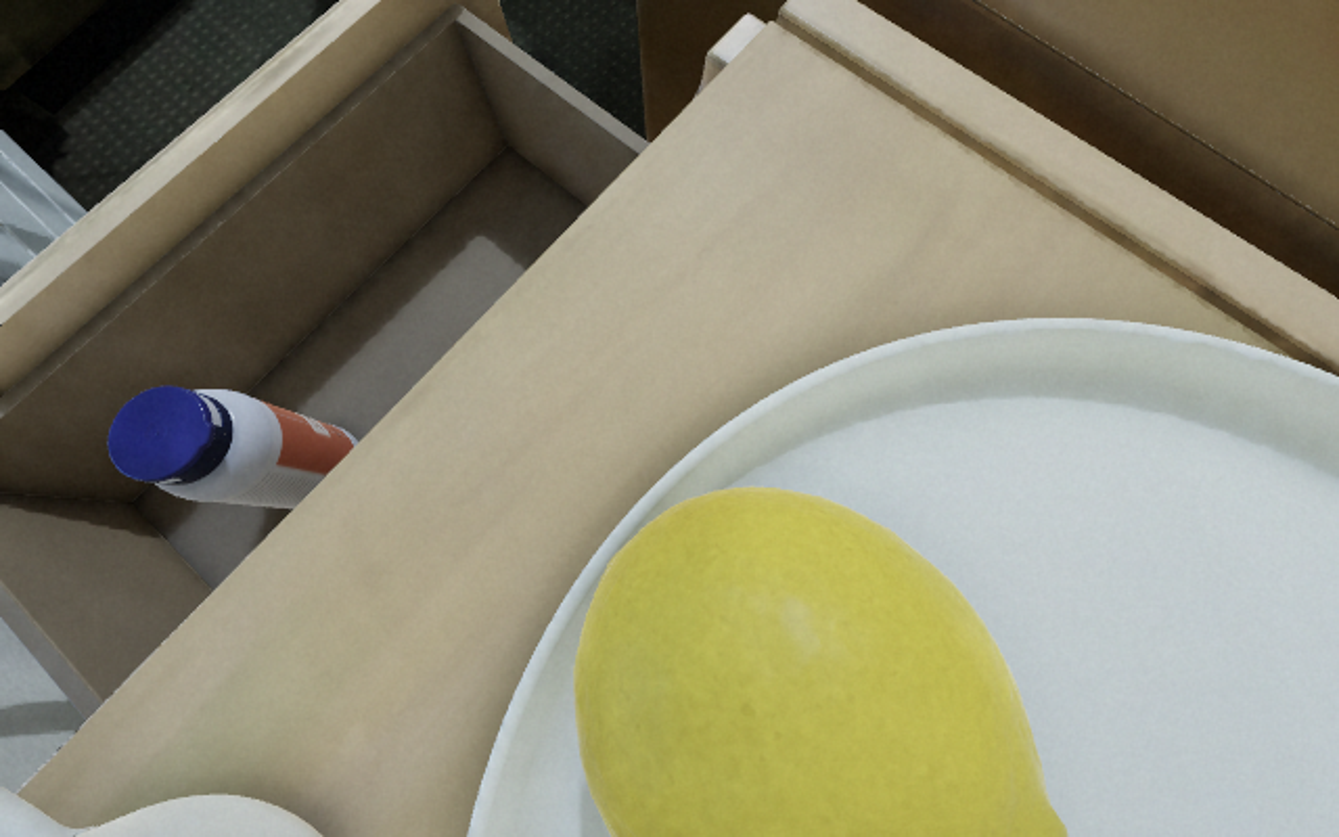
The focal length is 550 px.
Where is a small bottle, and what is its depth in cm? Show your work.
Position in the image: (268, 465)
Edge pixels: (242, 504), (276, 406)
Span in pixels = √((276 - 242)² + (504 - 406)²) = 104 px
Actual span ≈ 4.7 cm
Distance from the camera = focal length · actual span / span in pixels = 550 · 4.7 / 104 = 24.9 cm
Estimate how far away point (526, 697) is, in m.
0.112
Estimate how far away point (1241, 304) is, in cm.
14.6
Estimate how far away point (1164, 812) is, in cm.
11.7
